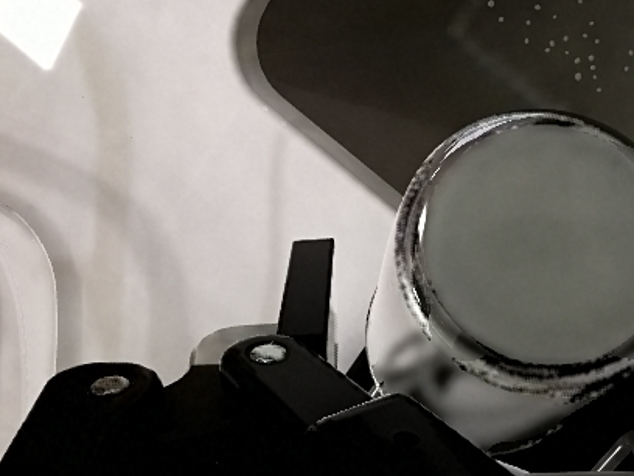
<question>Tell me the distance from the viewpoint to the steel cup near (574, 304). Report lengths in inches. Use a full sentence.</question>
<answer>Seen from the camera, the steel cup near (574, 304) lies at a depth of 6.5 inches.</answer>
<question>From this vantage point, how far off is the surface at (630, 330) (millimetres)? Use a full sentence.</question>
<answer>The surface at (630, 330) has a depth from the camera of 162 millimetres.</answer>
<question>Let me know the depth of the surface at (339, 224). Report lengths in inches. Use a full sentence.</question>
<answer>Seen from the camera, the surface at (339, 224) lies at a depth of 12.6 inches.</answer>
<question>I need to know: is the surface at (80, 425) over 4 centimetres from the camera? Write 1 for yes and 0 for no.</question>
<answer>1</answer>
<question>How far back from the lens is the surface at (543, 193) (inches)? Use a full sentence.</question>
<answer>From the lens, the surface at (543, 193) is about 6.7 inches away.</answer>
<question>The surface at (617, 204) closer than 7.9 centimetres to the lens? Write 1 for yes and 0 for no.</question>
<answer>0</answer>
